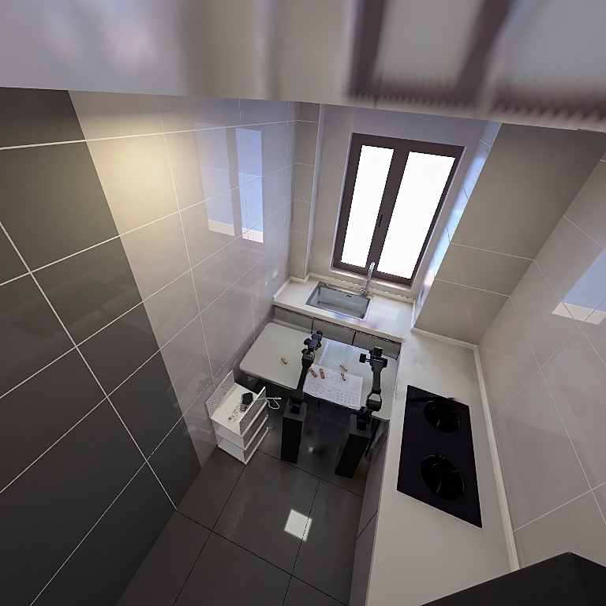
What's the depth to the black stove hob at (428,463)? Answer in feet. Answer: 5
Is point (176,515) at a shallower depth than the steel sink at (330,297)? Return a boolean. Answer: True
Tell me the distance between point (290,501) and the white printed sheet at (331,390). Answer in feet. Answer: 3
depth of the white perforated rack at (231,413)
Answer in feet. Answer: 7
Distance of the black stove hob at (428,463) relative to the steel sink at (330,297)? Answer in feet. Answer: 6
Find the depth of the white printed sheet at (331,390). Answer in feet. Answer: 7
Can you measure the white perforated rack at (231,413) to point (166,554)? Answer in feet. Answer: 3
